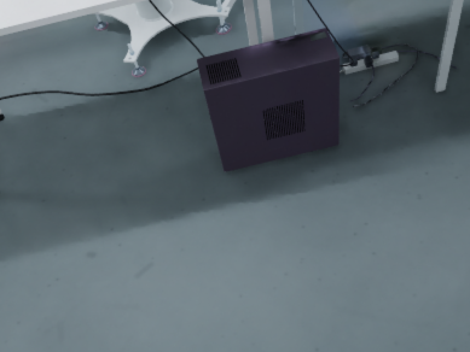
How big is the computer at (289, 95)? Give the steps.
Actual span ≈ 49.5 cm
Opposite edges: (210, 115), (339, 84)
Span in pixels = sqrt((339 - 210)^2 + (115 - 84)^2) = 133 px
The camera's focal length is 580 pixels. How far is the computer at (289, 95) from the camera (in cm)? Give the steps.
Depth = focal length * actual span / span in pixels = 580 * 49.5 / 133 = 215.9 cm
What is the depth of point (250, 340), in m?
2.009
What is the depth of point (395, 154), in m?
2.370
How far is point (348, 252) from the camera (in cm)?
214.7
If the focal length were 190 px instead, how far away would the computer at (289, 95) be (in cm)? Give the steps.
Depth = focal length * actual span / span in pixels = 190 * 49.5 / 133 = 70.7 cm
